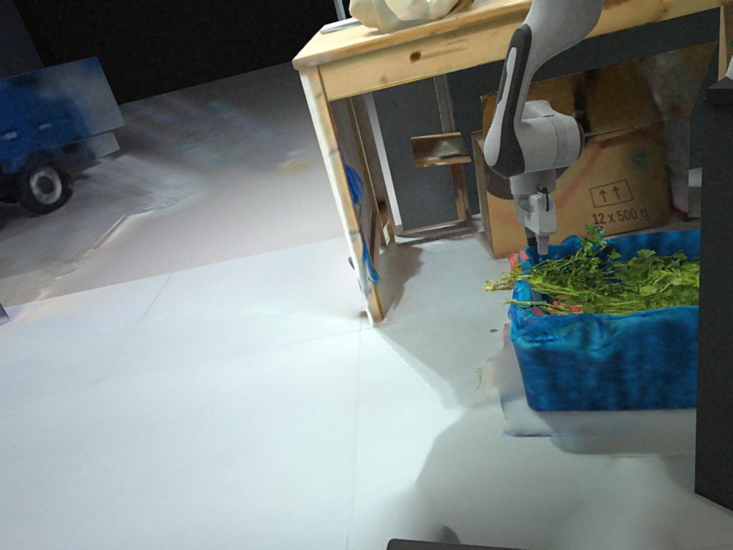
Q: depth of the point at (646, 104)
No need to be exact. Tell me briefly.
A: Around 5 ft.
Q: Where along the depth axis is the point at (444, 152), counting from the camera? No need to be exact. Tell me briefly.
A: The depth is 6 ft.
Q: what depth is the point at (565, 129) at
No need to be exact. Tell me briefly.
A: Maybe 3 ft.
